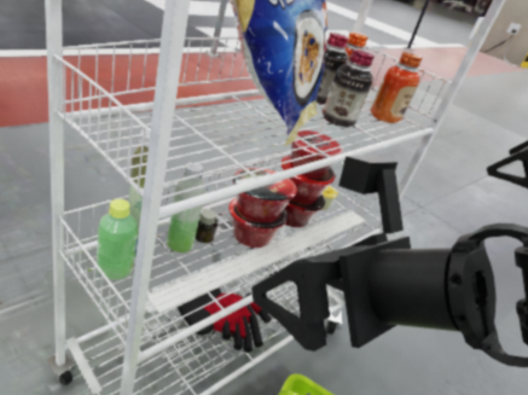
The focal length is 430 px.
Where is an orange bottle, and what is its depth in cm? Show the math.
Location: (405, 76)
Edges: (379, 86), (411, 99)
Span in pixels = sqrt((411 - 379)^2 + (99 - 86)^2) = 35 px
Actual span ≈ 6.6 cm
Depth = focal length * actual span / span in pixels = 430 * 6.6 / 35 = 81.1 cm
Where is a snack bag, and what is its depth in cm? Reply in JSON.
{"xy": [292, 17], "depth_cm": 59.0}
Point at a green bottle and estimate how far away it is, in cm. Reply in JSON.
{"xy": [117, 245], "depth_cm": 68.6}
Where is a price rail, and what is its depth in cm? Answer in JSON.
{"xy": [244, 267], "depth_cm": 81.4}
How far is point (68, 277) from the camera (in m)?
1.206
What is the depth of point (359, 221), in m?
1.028
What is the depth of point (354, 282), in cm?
30.4
